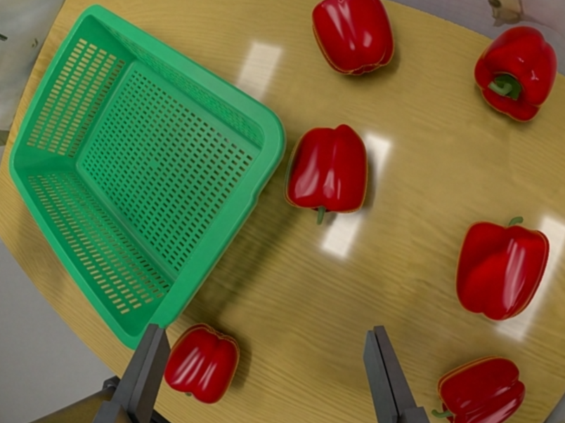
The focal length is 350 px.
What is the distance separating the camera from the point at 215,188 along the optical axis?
15.22 inches

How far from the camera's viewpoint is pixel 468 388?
241mm

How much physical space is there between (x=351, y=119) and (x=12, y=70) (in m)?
0.637

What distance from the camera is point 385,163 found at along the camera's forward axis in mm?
327

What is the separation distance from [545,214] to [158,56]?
0.400 metres

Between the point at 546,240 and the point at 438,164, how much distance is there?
0.415ft

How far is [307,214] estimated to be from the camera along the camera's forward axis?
0.352 meters

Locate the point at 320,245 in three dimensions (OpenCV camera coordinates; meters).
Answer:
(0.038, 0.035, 0.347)

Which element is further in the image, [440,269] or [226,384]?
[226,384]

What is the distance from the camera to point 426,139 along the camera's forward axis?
0.313m

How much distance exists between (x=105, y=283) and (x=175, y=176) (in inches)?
5.93

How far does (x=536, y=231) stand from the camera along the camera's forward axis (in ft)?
0.735

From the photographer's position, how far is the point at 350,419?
1.094 ft

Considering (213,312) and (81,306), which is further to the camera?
(81,306)

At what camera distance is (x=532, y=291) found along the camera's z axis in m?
0.221

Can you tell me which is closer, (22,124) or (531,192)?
(531,192)

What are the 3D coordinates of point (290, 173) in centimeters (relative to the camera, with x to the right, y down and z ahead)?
(0.7, -3.2, 29.2)
